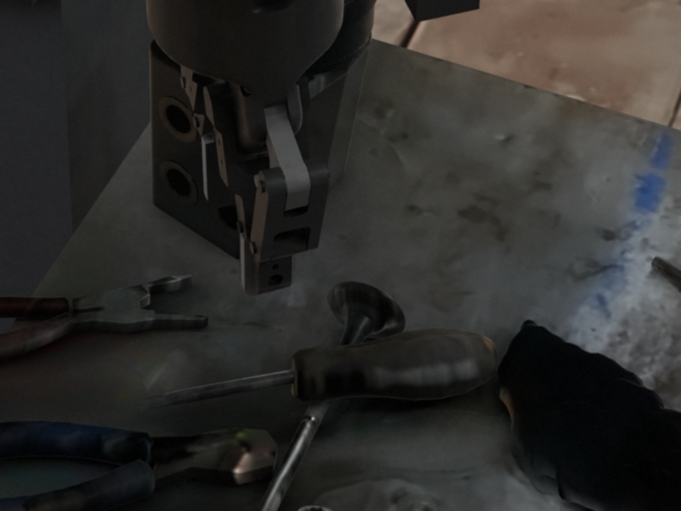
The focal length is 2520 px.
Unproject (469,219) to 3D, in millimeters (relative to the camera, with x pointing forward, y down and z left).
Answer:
(1258, -18, -64)

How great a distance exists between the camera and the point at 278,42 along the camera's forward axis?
3.043 ft

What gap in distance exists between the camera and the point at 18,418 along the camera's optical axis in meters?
1.157

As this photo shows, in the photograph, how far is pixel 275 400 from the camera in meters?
1.171

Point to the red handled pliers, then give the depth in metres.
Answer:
(123, 306), 1.197 metres

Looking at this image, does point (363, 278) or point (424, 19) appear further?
point (363, 278)

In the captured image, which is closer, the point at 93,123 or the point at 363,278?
the point at 363,278

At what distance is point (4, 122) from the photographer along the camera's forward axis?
1.454 metres

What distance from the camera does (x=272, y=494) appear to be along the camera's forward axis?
111.8 cm

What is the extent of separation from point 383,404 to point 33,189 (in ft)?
1.272

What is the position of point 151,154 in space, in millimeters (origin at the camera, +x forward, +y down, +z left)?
(1231, -49, 92)

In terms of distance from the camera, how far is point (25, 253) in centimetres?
152.9

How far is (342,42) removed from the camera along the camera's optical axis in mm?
1159

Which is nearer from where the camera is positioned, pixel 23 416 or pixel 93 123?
pixel 23 416

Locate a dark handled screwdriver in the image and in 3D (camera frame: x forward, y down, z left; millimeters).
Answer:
(444, 376), at (1148, 55, -47)

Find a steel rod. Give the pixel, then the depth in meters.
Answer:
[364, 321], 1.173 meters

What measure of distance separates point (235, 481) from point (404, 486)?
0.251 ft

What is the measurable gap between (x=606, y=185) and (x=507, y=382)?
0.161 metres

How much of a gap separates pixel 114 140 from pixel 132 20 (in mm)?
77

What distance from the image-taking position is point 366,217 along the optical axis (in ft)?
4.120
